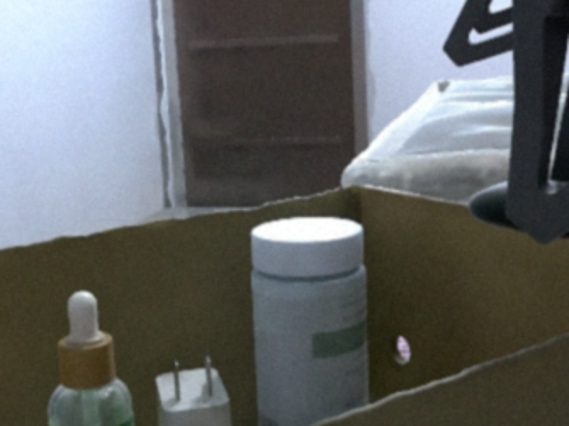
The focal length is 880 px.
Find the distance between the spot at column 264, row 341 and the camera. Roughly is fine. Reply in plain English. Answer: That's 38 centimeters.
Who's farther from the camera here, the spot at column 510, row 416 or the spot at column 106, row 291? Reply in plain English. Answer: It would be the spot at column 106, row 291.
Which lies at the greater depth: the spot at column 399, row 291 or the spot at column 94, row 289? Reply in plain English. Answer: That's the spot at column 399, row 291.
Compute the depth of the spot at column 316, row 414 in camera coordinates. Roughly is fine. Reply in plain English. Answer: It's roughly 38 centimeters from the lens.
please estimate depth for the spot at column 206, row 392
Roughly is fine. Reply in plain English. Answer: I'd estimate 36 centimeters.
